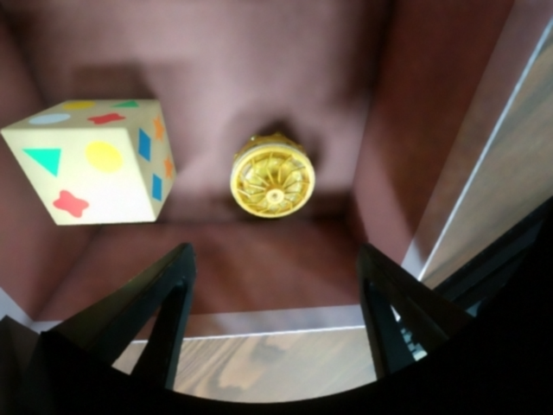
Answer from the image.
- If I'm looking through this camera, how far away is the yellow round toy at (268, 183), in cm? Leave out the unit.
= 15.0
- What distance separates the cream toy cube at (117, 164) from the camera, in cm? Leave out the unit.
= 11.7
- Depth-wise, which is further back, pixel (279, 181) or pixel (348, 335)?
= pixel (348, 335)
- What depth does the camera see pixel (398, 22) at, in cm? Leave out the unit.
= 12.6
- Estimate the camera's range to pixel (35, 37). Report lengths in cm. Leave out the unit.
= 12.8
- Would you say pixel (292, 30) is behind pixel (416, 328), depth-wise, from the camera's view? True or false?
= True.
